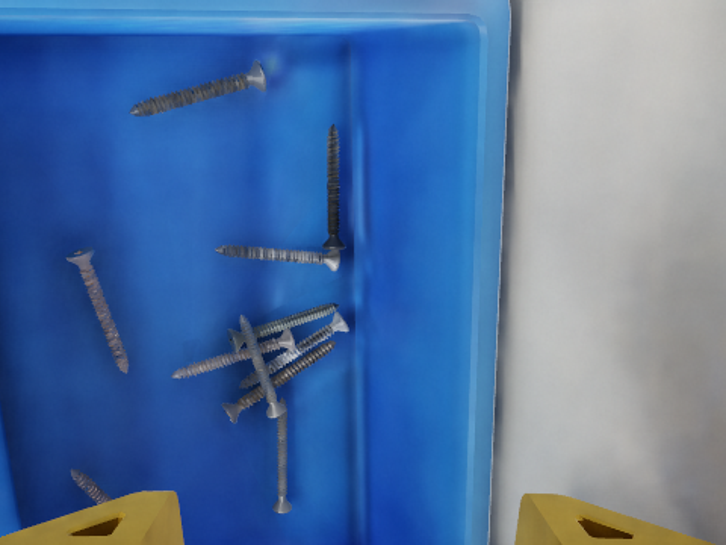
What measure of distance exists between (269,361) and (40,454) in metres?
0.055

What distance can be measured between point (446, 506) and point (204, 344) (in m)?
0.065

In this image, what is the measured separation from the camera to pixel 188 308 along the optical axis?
15.5 cm

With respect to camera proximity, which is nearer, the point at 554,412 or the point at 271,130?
the point at 554,412

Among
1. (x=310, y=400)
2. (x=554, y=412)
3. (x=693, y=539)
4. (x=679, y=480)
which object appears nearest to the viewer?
(x=693, y=539)

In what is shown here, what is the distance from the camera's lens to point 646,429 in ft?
0.333

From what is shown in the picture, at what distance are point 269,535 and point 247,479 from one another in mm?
19

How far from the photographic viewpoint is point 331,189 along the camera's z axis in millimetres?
160

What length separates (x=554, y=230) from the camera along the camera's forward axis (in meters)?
0.115

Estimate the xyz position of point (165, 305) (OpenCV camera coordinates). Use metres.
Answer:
(-0.045, 0.007, 0.153)

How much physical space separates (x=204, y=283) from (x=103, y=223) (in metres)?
0.026

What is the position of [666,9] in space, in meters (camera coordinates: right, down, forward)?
(0.039, -0.034, 0.091)

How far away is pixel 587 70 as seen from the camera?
10.5cm

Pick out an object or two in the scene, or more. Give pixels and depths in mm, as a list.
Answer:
- metal screw [141, 109]: 138 mm

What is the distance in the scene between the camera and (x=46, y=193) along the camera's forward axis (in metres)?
0.137

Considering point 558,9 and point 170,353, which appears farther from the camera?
point 170,353

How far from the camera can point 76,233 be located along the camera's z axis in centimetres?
14.1

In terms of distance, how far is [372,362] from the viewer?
16.8 cm
